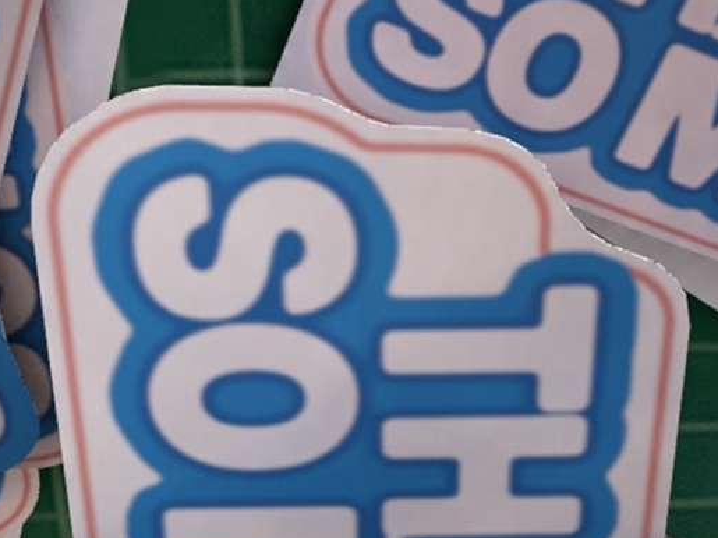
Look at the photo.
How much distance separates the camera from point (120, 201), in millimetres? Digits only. 86
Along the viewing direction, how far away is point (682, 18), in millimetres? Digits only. 128
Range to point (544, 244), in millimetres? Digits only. 87
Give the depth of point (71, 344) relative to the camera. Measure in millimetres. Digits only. 92
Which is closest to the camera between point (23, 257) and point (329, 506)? point (329, 506)
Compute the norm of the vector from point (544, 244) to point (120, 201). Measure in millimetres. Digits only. 24
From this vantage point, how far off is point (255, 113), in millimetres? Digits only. 83
